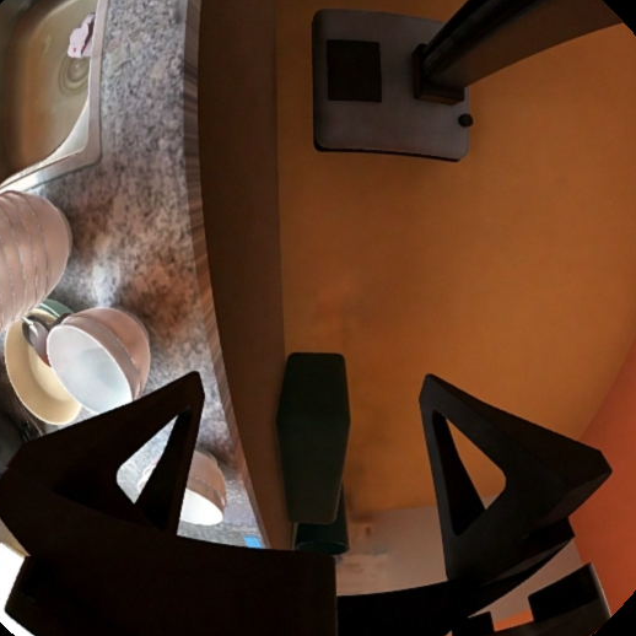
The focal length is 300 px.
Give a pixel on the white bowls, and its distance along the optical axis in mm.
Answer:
[82, 364], 241 mm

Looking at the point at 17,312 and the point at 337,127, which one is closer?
the point at 17,312

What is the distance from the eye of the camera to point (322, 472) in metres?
1.021

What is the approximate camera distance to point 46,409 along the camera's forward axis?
0.260m

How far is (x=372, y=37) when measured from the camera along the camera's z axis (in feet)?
1.855

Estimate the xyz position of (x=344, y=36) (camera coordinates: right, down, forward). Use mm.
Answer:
(87, -785, 567)

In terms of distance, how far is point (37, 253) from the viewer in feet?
0.524

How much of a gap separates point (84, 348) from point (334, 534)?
1518 mm

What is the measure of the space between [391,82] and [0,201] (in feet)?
2.908

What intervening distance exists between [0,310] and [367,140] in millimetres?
856

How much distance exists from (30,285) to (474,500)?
310 mm

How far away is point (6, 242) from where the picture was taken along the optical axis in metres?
0.127

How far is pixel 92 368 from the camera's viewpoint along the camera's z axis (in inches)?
9.83

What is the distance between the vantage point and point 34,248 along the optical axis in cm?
15.6

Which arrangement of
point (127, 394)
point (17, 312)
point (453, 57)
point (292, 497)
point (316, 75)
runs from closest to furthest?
point (17, 312)
point (127, 394)
point (453, 57)
point (316, 75)
point (292, 497)

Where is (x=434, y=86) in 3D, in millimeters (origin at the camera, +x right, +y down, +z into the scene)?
(308, -591, 566)

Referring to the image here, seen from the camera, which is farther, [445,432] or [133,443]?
[445,432]

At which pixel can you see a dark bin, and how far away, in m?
[313, 478], 1.043 m

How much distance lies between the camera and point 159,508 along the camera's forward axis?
0.076 m
